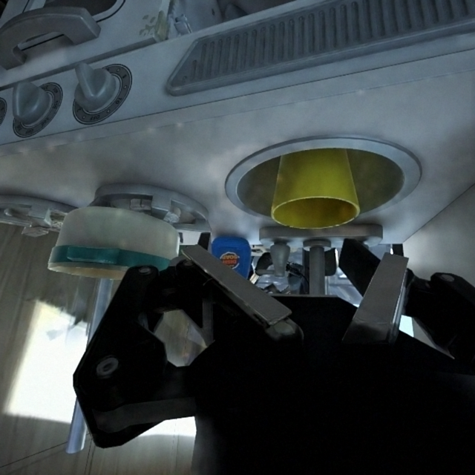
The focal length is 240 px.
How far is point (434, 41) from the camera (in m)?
0.12
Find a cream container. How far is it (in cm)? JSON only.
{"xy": [139, 237], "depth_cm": 22.8}
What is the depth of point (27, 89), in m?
0.21
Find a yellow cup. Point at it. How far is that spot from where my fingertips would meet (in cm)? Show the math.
Where the fingertips would meet: pixel (274, 240), depth ≈ 17.3 cm
Yellow cup: pixel (310, 177), depth ≈ 19.8 cm
Ahead = object depth − fingertip depth = 19.8 − 17.3 = 2.5 cm
Right of the fingertips ≈ 3.3 cm
Down from the fingertips ≈ -5.0 cm
Straight-line distance = √(ahead² + right² + down²) = √(2.5² + 3.3² + (-5.0)²) = 6.5 cm
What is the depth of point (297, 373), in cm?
6.6
